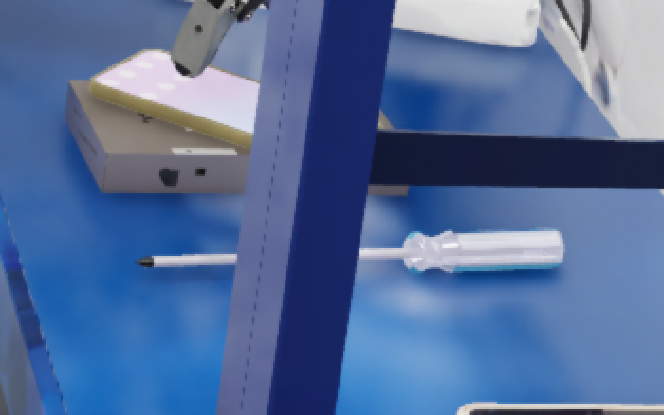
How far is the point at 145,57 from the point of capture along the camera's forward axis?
2107 mm

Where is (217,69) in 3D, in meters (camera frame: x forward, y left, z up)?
(2.104, 0.066, 0.080)

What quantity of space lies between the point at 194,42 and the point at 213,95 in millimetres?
83

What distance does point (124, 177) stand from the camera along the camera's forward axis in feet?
6.572

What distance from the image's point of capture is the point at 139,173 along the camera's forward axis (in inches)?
78.92

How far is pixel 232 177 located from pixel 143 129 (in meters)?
0.058

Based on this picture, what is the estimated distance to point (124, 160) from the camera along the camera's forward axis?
199.9 centimetres

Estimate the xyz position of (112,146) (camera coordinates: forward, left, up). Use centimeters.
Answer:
(200.4, 12.0, 3.3)

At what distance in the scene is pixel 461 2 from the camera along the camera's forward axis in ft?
7.495

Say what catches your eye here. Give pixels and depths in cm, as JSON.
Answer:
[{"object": "flat rectangular box", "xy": [133, 167], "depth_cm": 200.2}]

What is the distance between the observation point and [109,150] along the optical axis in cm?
199.9

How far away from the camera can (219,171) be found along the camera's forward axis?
2017 mm

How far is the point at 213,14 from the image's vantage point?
1.975 meters
